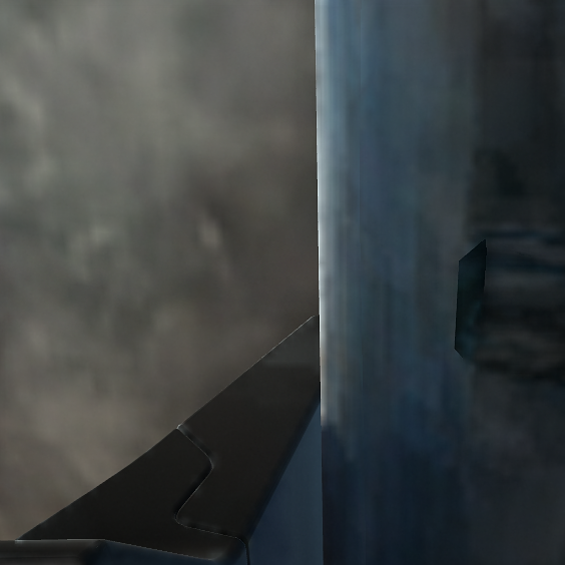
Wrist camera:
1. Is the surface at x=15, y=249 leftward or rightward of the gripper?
Left
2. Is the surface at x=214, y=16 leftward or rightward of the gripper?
Left
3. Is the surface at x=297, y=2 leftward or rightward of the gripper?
Left
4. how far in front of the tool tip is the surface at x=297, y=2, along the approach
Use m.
0.043 m
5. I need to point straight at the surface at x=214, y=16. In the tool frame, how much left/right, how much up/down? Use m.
Left by 0.034 m, then up by 0.032 m
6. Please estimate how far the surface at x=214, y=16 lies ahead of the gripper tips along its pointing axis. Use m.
0.046 m
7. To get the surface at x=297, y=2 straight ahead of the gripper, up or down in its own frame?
Up
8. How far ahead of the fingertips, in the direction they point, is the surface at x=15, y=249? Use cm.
5.3 cm
